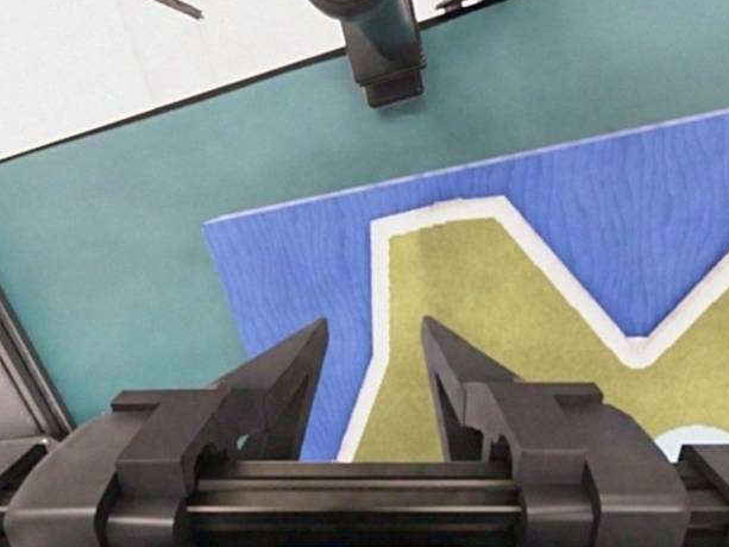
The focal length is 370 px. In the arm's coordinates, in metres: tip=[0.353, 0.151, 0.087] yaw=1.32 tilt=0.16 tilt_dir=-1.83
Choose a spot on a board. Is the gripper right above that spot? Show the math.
Board: at (293, 274)
Going straight down, the gripper lands at: (387, 304)
Error right in the picture ≈ -0.050 m
Error up in the picture ≈ 0.011 m
Picture right, in the arm's axes = (cos(yaw), sin(yaw)) = (cos(1.32), sin(1.32)) = (0.248, 0.969)
Picture up, in the arm's axes = (-sin(yaw), cos(yaw)) = (-0.969, 0.248)
Move = error right * picture right + error up * picture up = -0.050 * (0.248, 0.969) + 0.011 * (-0.969, 0.248) = (-0.023, -0.046) m
Target = tip + move = (0.353, 0.151) + (-0.023, -0.046) = (0.330, 0.105) m
Distance to move = sqrt((-0.023)^2 + (-0.046)^2) = 0.051 m
Lined up (within 0.02 m)? 0.051 >= 0.02, so no
